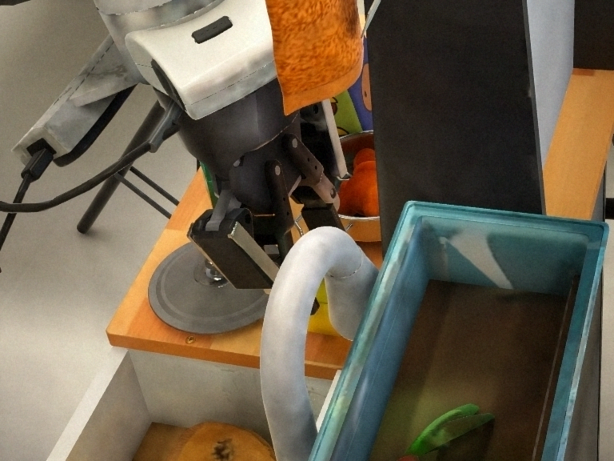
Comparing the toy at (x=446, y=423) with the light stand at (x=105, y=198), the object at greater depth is the light stand.
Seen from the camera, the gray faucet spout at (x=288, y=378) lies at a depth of 559 mm.
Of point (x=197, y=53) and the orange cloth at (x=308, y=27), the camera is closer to the orange cloth at (x=308, y=27).
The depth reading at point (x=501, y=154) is 661 mm.
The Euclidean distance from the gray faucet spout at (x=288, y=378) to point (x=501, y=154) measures 179 mm.
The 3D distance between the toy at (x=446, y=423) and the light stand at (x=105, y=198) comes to 1222 mm.
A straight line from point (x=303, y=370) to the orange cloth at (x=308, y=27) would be 159 mm long.
